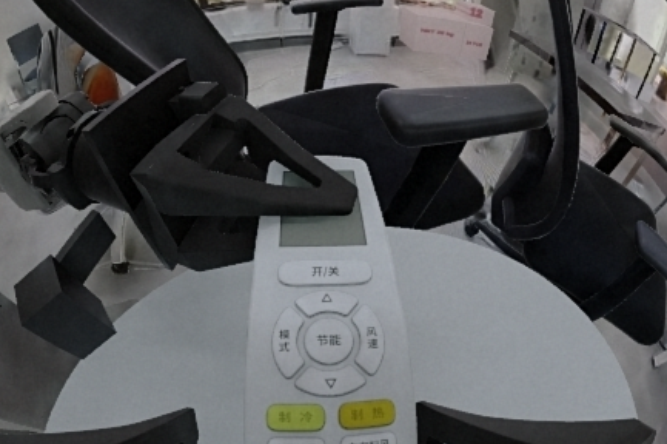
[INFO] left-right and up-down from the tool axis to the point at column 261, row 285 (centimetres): left: 1.4; up: 5.0
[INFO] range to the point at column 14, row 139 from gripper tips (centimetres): 25.9
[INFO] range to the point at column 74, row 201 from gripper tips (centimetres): 17.4
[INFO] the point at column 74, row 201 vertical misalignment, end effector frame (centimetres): up: 8.4
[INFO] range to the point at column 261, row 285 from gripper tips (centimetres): 5.3
